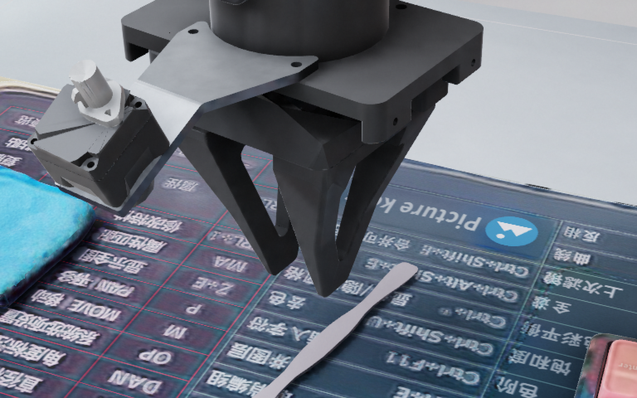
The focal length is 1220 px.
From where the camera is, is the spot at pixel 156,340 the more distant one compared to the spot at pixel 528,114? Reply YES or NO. NO
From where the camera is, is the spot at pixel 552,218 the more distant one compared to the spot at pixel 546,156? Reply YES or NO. NO
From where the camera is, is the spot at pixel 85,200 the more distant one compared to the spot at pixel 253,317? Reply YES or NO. NO
